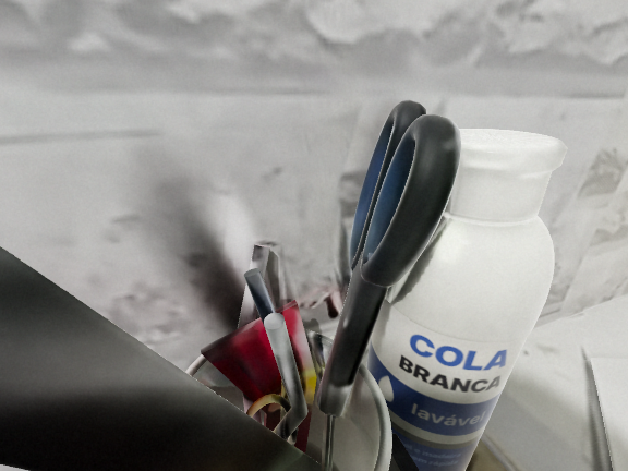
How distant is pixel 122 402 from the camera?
57 millimetres

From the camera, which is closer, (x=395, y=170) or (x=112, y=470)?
(x=112, y=470)

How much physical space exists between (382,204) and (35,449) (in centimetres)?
10.4

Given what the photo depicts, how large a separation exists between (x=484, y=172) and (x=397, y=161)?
2.5 centimetres

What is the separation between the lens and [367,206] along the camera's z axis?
142mm

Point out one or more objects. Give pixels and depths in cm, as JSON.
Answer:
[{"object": "grey bent rod", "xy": [299, 410], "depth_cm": 10.1}]

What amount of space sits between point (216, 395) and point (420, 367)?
0.081m

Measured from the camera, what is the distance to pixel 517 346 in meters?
0.116

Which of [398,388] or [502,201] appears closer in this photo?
[502,201]

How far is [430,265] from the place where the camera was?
0.349 ft

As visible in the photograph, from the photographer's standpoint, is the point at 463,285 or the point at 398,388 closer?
the point at 463,285

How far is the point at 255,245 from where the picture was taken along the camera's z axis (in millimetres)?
135

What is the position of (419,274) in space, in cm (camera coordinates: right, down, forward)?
(3.6, 1.3, 10.9)

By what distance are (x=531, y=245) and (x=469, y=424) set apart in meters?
0.080

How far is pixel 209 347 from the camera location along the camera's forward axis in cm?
12.0

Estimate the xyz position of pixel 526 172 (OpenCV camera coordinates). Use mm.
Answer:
(59, -18, 93)

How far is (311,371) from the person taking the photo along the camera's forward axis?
5.78 inches

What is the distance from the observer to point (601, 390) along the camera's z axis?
0.235 metres
